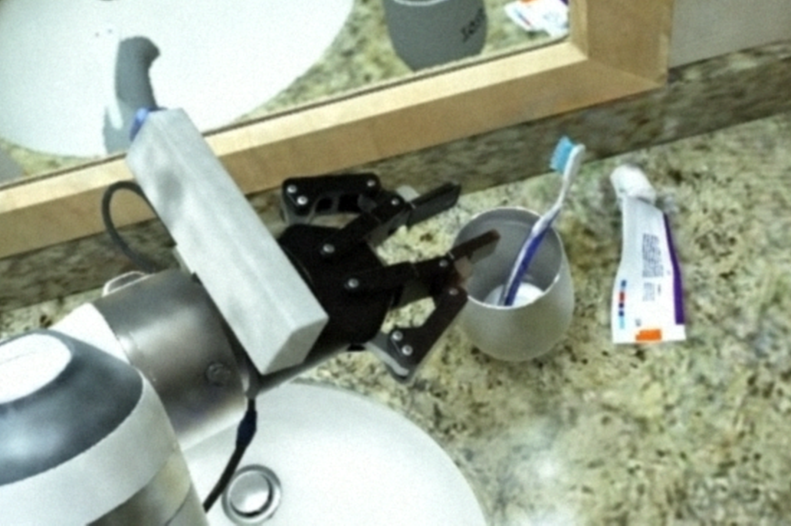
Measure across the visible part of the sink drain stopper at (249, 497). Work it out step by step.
Real size ≈ 3.6 cm
Edges: (249, 473), (249, 513)
Apparent size = 513 - 473 = 40 px
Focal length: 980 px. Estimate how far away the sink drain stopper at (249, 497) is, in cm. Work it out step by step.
Depth = focal length × real size / apparent size = 980 × 3.6 / 40 = 88.2 cm
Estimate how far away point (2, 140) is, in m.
0.674
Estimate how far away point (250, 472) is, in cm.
89.5
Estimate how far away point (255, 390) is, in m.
0.508
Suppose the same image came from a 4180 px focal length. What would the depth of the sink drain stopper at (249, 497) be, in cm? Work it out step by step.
Depth = focal length × real size / apparent size = 4180 × 3.6 / 40 = 376.2 cm
